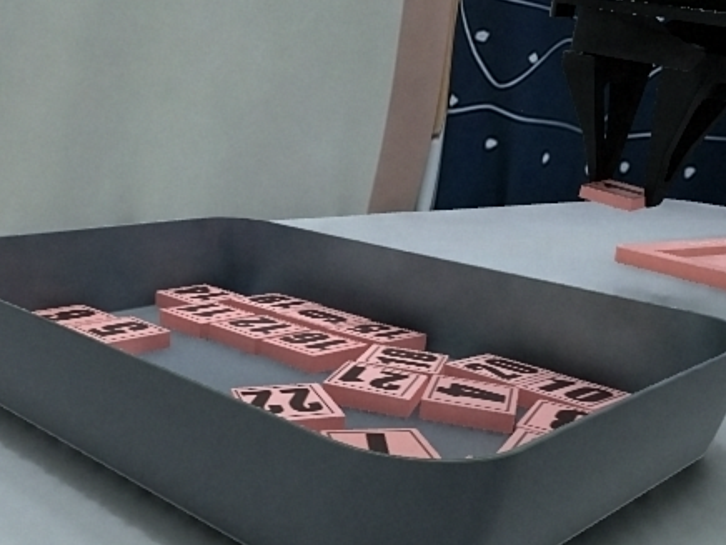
Seen from the camera, the dark grey tray at (174, 400) lies at a depth of 22 cm.
Seen from the camera, the pink number tile at (603, 194) lies at a depth of 50 cm.
Seen from the camera, pixel (495, 214) lies at a depth of 85 cm.
Seen from the camera, pixel (295, 324) lies at a depth of 40 cm.
Seen from the camera, pixel (208, 502) lies at a depth of 23 cm.
Seen from the camera, pixel (405, 449) lies at a depth of 27 cm.
From the lens, pixel (125, 250) is about 42 cm away.
